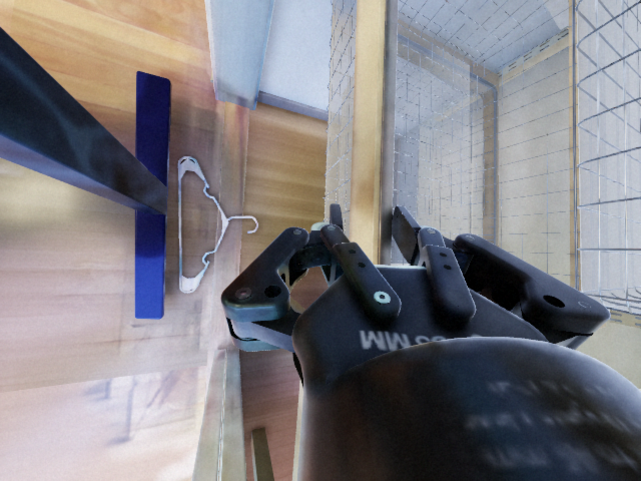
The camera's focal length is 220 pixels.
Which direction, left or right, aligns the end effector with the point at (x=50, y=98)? Left.
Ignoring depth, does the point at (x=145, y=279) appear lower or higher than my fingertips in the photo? Lower.
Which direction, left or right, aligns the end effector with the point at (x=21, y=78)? Left.
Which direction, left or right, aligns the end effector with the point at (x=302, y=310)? Left.
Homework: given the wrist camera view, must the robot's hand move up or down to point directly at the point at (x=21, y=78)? Up.
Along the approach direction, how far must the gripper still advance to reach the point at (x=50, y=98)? 3.6 inches.
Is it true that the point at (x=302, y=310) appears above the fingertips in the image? No.
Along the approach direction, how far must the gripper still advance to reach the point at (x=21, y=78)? 2.6 inches.
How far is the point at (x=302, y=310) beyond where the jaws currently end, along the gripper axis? 6.9 inches.
